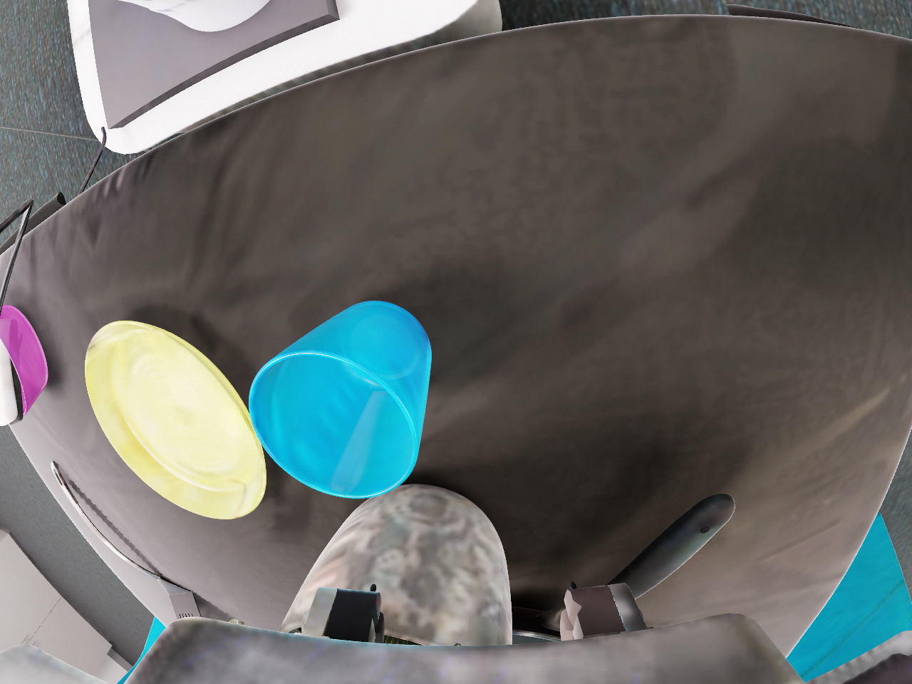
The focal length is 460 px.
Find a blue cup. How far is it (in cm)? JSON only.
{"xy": [345, 436], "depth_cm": 22.5}
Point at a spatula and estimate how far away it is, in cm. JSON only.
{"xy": [184, 603], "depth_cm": 47.1}
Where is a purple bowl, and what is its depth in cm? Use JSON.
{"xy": [30, 350], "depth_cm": 29.1}
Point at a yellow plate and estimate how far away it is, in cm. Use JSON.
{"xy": [167, 447], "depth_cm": 32.7}
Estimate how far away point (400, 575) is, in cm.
20.3
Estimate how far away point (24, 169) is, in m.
0.835
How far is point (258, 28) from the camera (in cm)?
28.3
